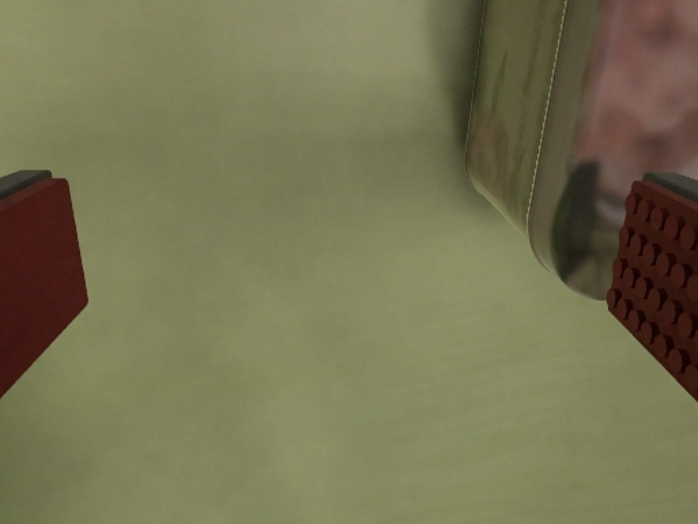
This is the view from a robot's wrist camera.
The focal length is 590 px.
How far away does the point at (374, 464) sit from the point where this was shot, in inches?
9.7
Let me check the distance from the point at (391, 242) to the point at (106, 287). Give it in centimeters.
10.2
